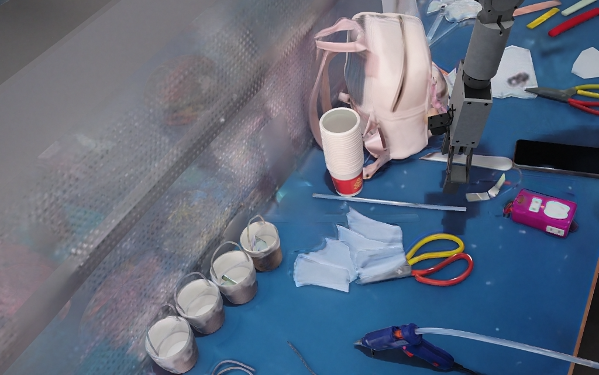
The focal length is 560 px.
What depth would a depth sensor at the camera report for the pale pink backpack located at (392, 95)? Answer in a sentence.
The camera's distance to the pale pink backpack located at (392, 95) comes out to 103.0 centimetres.

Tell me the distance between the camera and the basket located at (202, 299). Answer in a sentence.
The basket located at (202, 299) has a depth from the camera of 96.4 centimetres.

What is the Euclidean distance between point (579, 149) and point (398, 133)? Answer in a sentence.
The real-world distance between point (579, 149) and point (398, 133) is approximately 34.5 centimetres.

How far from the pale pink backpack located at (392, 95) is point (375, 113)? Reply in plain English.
Straight-line distance, point (375, 113) to the pale pink backpack located at (392, 95): 6.6 centimetres.

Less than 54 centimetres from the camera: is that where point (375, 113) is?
No

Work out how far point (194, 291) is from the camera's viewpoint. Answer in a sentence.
Measured from the camera, point (194, 291) is 94.7 centimetres away.

